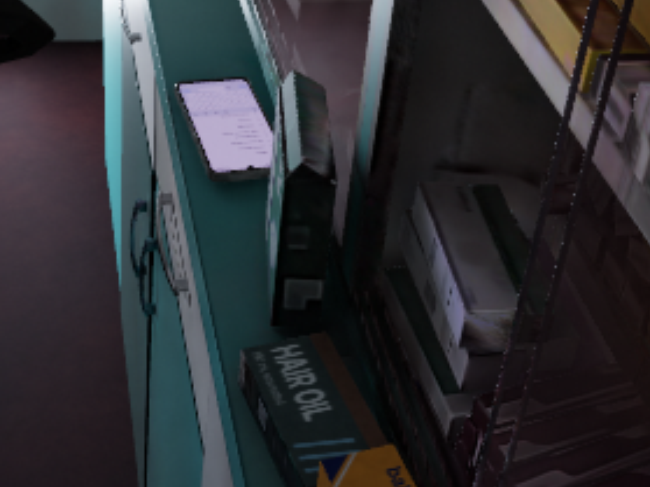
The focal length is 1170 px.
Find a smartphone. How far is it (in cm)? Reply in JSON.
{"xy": [248, 143], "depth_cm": 109.0}
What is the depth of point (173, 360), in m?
1.29
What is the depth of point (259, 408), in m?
0.80
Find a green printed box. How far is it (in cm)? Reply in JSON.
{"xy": [308, 175], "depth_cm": 83.5}
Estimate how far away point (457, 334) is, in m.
0.75
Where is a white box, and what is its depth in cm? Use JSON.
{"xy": [469, 250], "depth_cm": 78.6}
